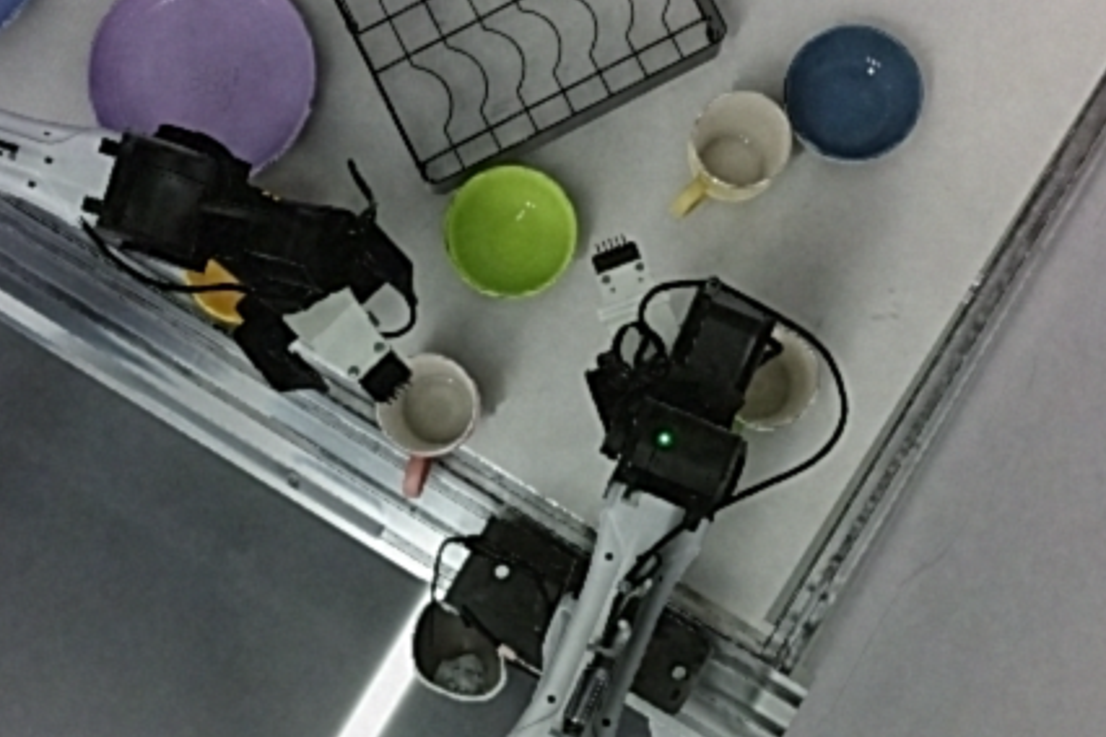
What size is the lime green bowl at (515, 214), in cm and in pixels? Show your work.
Physical span ≈ 11.2 cm
Edge pixels: (443, 232), (576, 232)
Span in the image = 576 - 443 = 133 px
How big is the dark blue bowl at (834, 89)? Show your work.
Physical span ≈ 11.7 cm
Edge pixels: (784, 93), (924, 93)
Span in the image = 924 - 784 = 140 px
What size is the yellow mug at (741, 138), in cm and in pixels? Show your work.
Physical span ≈ 9.0 cm
Edge pixels: (724, 199), (755, 91)
Span in the image = √((755 - 724)² + (199 - 91)²) = 112 px
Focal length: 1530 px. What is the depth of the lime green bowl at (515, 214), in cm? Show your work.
Distance = focal length × physical span / span in the image = 1530 × 11.2 / 133 = 128.8 cm
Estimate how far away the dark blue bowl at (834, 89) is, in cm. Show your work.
Distance = focal length × physical span / span in the image = 1530 × 11.7 / 140 = 127.9 cm
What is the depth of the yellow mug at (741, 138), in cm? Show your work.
Distance = focal length × physical span / span in the image = 1530 × 9.0 / 112 = 122.9 cm
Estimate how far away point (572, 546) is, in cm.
131.9
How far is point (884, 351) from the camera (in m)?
1.325
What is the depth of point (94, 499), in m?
1.336
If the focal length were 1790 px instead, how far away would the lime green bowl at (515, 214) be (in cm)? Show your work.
Distance = focal length × physical span / span in the image = 1790 × 11.2 / 133 = 150.7 cm
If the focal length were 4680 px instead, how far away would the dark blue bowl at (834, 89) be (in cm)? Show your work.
Distance = focal length × physical span / span in the image = 4680 × 11.7 / 140 = 391.1 cm
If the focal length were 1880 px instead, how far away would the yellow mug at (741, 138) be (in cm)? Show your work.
Distance = focal length × physical span / span in the image = 1880 × 9.0 / 112 = 151.1 cm
